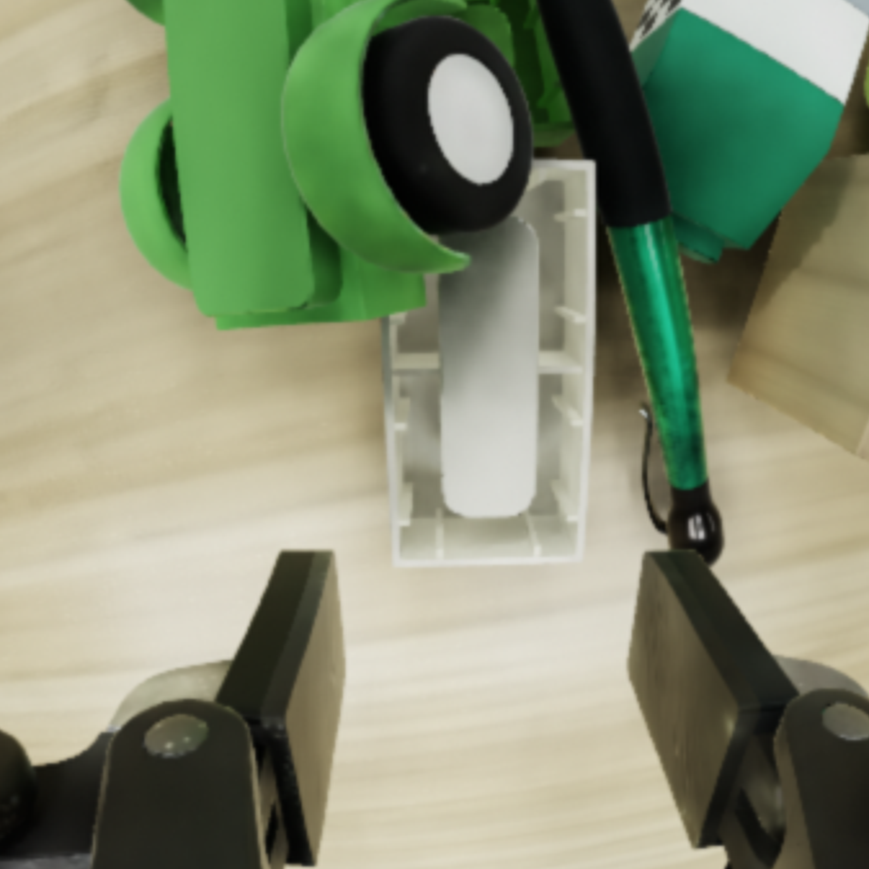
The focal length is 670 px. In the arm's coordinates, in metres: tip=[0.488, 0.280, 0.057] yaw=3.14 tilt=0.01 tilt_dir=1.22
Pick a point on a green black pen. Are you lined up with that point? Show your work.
Green black pen: at (663, 326)
Going straight down, the gripper lands at: (479, 561)
Offset right in the image ≈ 0.030 m
Offset up in the image ≈ 0.038 m
Image right, in the arm's axes = (cos(yaw), sin(yaw)) = (cos(3.14), sin(3.14)) = (-1.000, 0.002)
Image up, in the arm's axes = (-sin(yaw), cos(yaw)) = (-0.002, -1.000)
Move = offset right × image right + offset up × image up = 0.030 × (-1.000, 0.002) + 0.038 × (-0.002, -1.000) = (-0.030, -0.038) m
Target = tip + move = (0.488, 0.280) + (-0.030, -0.038) = (0.458, 0.242) m
Length of the move = √((-0.030)² + (-0.038)²) = 0.048 m
Lined up (within 0.02 m)? 0.048 ≥ 0.02, so no
